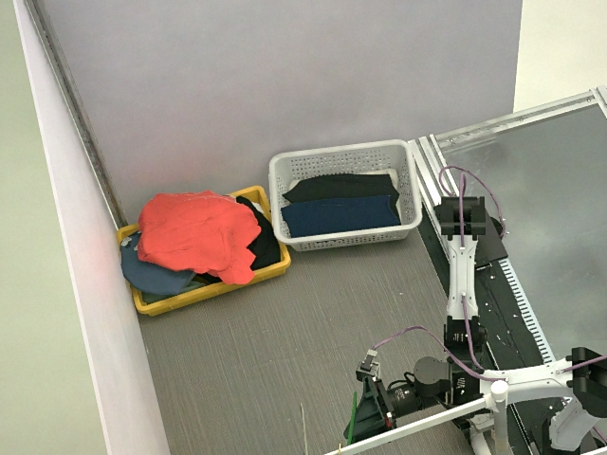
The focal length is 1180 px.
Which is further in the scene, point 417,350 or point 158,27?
point 417,350

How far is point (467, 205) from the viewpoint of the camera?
8.008 feet

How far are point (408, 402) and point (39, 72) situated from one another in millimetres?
921

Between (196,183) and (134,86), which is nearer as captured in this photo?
(134,86)

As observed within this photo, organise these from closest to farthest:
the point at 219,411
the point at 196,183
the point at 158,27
the point at 158,27, the point at 219,411, the point at 196,183

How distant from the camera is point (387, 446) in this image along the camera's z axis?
2564mm

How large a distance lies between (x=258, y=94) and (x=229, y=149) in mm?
190

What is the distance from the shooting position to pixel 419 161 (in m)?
2.984

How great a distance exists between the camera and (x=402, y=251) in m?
2.839

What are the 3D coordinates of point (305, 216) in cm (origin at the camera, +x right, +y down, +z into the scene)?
(0.6, -2.6, 283.6)

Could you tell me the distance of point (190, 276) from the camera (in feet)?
8.995

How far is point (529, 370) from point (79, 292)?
873mm

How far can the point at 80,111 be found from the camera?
2.540 metres

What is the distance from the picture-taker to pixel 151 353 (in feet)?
9.016

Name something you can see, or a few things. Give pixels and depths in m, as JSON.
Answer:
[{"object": "black garment", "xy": [348, 184], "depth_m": 2.887}, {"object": "white bin", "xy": [277, 175], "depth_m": 2.889}, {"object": "red garment", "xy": [176, 229], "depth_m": 2.731}]

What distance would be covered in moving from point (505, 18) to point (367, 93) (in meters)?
0.365

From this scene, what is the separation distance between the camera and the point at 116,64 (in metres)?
2.511

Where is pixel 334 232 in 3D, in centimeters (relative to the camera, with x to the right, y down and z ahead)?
(7.3, 1.2, 280.5)
